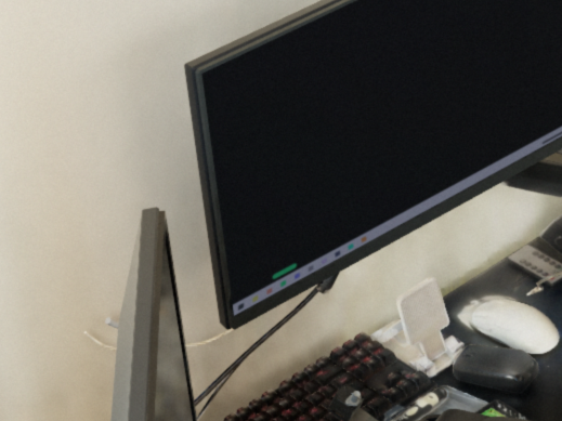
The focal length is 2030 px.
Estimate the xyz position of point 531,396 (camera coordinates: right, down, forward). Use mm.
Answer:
(291, 217, 2362)

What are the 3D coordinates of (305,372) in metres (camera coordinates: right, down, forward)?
(0.029, 0.191, 2.385)

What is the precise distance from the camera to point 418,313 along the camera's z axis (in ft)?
7.850

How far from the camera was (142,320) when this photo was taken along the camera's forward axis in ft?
5.657

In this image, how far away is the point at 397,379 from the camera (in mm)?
2359

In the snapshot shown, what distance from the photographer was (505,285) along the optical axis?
8.349 feet

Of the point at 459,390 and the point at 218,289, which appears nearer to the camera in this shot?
the point at 218,289

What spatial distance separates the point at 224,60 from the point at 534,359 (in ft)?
2.068

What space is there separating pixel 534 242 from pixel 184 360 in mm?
788

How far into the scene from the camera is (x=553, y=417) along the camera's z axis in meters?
2.328

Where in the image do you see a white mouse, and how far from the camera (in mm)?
(523, 324), 2423 mm

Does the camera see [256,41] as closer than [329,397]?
Yes

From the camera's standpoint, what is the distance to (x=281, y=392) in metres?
2.370

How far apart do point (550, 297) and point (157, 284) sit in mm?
866

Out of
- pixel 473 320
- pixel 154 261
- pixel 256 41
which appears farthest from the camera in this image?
pixel 473 320

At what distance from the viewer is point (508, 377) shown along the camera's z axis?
2358mm

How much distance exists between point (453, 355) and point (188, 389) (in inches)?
20.72

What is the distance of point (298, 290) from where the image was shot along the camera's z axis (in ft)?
7.105
